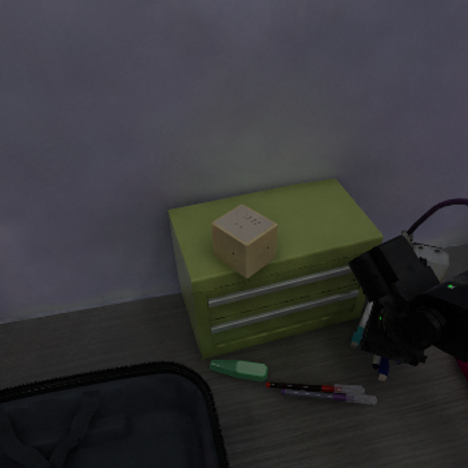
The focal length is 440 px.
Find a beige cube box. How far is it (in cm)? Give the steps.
Position in the image: (245, 233)
Endpoints: (215, 220), (273, 259)
Size in pixels = √((273 − 215)² + (259 − 220)²) = 70 px
True size ≈ 9.4 cm
Distance from the camera = focal length × true size / size in pixels = 440 × 9.4 / 70 = 59.1 cm
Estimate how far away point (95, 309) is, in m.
0.778
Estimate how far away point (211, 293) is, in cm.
59.9
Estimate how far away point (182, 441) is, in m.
0.586
